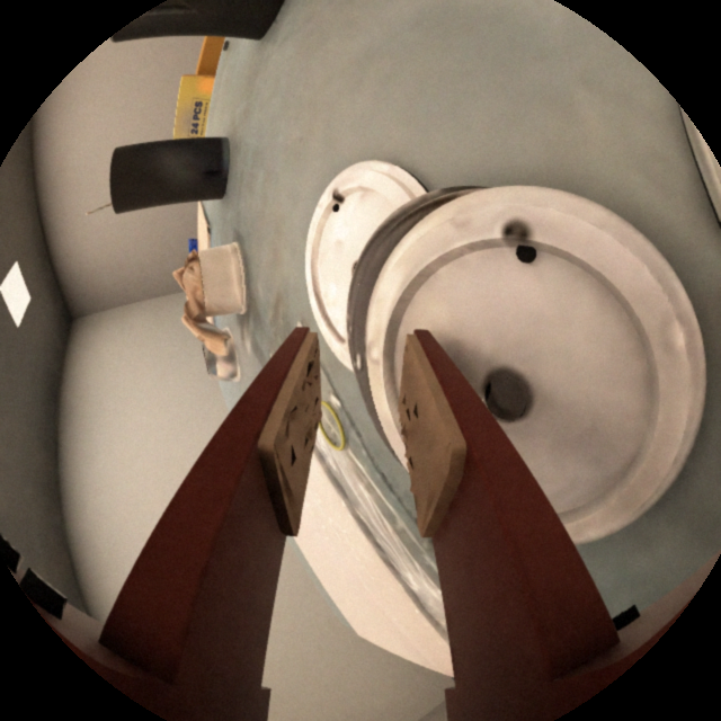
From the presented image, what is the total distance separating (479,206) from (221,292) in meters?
0.27

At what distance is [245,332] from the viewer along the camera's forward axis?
0.33 metres

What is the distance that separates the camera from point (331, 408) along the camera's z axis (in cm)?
16.1

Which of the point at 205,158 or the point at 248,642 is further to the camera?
the point at 205,158

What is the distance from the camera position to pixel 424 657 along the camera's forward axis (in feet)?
0.48

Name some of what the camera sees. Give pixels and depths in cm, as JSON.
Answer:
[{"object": "beige cloth", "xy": [212, 344], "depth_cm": 28.1}, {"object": "off-white short cylinder", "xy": [233, 297], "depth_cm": 27.3}]

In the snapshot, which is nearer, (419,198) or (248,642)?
(248,642)

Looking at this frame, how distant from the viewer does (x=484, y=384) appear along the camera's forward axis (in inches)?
2.47

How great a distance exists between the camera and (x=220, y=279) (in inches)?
10.08

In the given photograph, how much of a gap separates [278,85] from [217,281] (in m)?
0.20

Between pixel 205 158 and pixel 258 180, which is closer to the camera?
pixel 258 180

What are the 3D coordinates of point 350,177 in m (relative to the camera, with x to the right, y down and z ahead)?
(-0.004, -0.073, 0.096)

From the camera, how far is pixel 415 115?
0.227ft

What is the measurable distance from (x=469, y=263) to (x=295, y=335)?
41 mm

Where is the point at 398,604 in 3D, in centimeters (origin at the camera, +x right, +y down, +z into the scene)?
(2.8, 18.3, 15.5)

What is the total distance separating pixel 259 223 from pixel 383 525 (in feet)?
0.80

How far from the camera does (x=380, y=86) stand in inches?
2.91

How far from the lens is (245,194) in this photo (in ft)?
0.76
